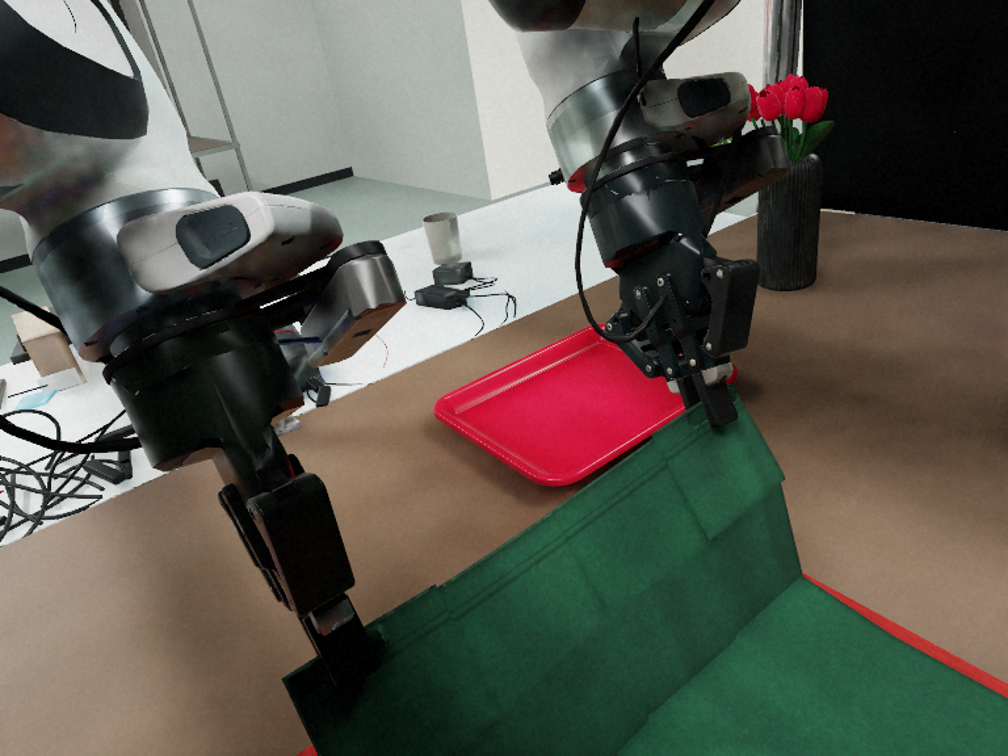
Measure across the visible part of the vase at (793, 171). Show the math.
True size ~ 32.8 cm
Endpoints: (787, 76), (801, 289)
Size in the image = sqrt((801 - 787)**2 + (289 - 76)**2) = 213 px
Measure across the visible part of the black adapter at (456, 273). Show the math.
True size ~ 8.1 cm
Endpoints: (433, 275), (472, 272)
Size in the image = sqrt((472 - 433)**2 + (275 - 272)**2) = 39 px
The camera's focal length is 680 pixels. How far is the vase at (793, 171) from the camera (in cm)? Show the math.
Distance = focal length * true size / size in the image = 680 * 32.8 / 213 = 104.7 cm
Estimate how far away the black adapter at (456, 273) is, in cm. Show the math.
Distance = focal length * true size / size in the image = 680 * 8.1 / 39 = 141.2 cm
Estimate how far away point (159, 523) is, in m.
0.809
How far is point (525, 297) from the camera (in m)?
1.288
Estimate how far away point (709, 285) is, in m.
0.418
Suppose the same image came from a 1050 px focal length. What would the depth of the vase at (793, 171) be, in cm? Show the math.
Distance = focal length * true size / size in the image = 1050 * 32.8 / 213 = 161.7 cm
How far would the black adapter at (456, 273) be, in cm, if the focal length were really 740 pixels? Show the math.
Distance = focal length * true size / size in the image = 740 * 8.1 / 39 = 153.7 cm
